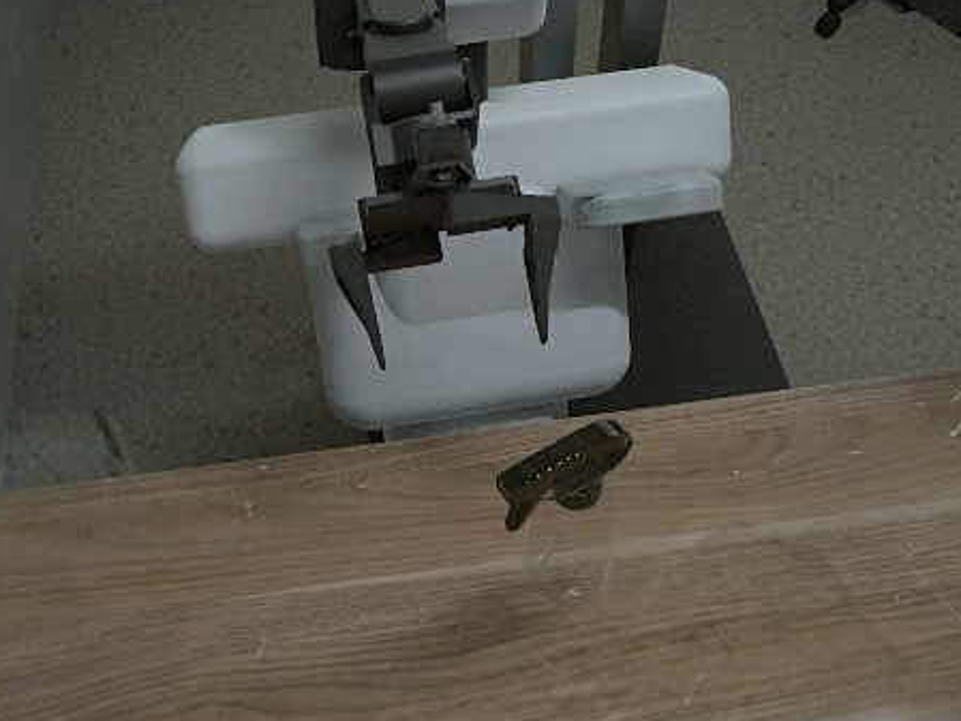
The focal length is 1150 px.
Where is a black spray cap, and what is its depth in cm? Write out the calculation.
Pixel: (585, 456)
Opposite edges: (509, 509), (633, 440)
Span in pixels = √((633 - 509)² + (509 - 440)²) = 142 px
Actual span ≈ 8.4 cm
Depth = focal length · actual span / span in pixels = 1150 · 8.4 / 142 = 68.0 cm
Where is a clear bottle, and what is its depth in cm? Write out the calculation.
Pixel: (557, 574)
Opposite edges: (524, 538), (613, 545)
Span in pixels = √((613 - 524)² + (545 - 538)²) = 89 px
Actual span ≈ 5.7 cm
Depth = focal length · actual span / span in pixels = 1150 · 5.7 / 89 = 73.7 cm
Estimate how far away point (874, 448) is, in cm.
85.6
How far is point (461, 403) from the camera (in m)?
1.156
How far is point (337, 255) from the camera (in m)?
0.701
